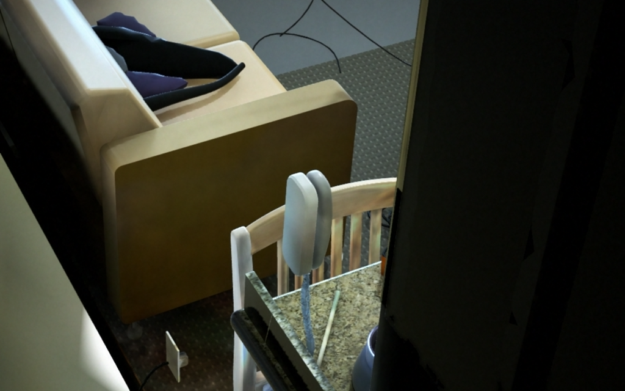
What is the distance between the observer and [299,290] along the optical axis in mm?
2798

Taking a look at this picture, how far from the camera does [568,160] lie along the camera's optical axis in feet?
5.172

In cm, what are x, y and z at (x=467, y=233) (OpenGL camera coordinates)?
(20.6, -5.1, -183.2)

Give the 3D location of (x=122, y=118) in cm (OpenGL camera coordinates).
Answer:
(-48.7, 19.8, -351.3)

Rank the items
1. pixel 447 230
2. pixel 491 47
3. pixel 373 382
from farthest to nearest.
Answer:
pixel 373 382, pixel 447 230, pixel 491 47

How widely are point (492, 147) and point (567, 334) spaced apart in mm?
248

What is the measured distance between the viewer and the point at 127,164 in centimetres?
348.3

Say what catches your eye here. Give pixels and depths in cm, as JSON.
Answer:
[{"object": "wall phone handset", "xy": [308, 226], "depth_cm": 234.6}, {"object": "coiled cord", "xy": [304, 303], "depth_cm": 247.9}, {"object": "thin pale stick", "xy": [320, 360], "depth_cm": 264.9}]

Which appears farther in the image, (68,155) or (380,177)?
(380,177)

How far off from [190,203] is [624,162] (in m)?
2.306

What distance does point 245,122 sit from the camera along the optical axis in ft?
11.928

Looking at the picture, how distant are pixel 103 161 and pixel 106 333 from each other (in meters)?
0.591

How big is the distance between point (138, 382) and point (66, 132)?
2.291 ft

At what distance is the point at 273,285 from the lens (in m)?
4.163

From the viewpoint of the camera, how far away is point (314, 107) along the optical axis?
3702 mm

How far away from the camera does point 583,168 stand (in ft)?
5.126

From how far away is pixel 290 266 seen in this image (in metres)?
2.449

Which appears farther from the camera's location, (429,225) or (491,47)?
(429,225)
